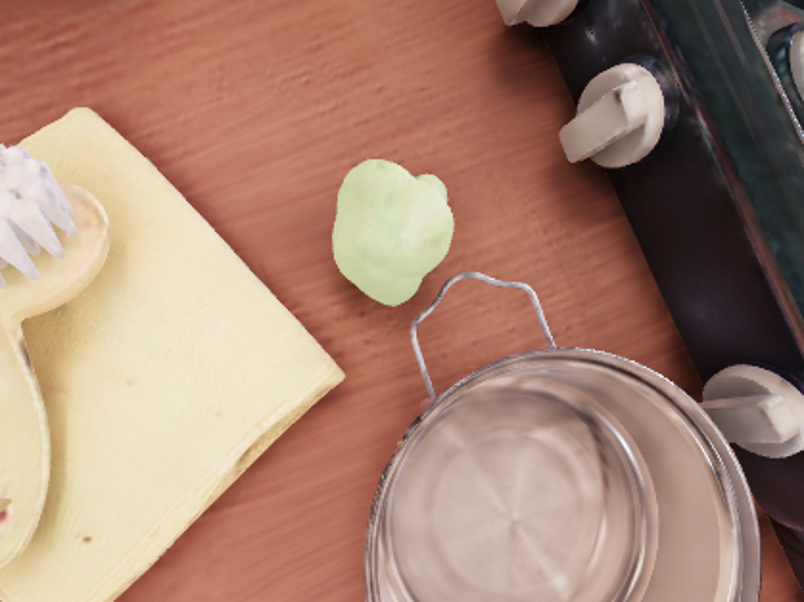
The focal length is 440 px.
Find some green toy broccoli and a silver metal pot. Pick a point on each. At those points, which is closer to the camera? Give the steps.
Green toy broccoli: pixel (384, 261), depth: about 10.8 cm
Silver metal pot: pixel (499, 545), depth: about 13.2 cm
Compare the depths: 10.8 < 13.2
Answer: green toy broccoli
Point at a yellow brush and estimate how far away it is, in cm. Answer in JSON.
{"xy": [31, 232], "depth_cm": 9.2}
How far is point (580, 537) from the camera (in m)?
0.135
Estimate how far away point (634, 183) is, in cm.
13.5
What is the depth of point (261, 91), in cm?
13.7
